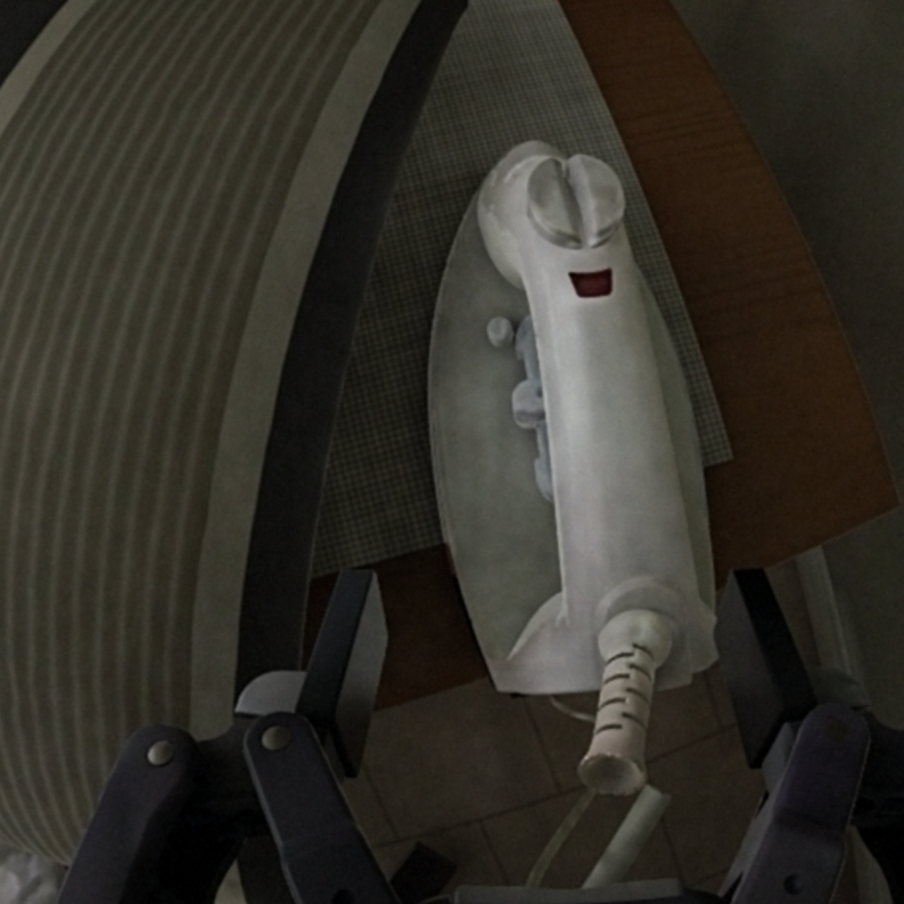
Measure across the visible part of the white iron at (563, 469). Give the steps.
True size: about 11.0 cm
Opposite edges: (436, 488), (700, 450)
Apparent size = sqrt((700 - 436)^2 + (488 - 450)^2) = 267 px
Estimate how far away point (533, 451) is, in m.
0.231
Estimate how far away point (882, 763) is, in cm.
8.0
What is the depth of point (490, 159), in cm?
29.6
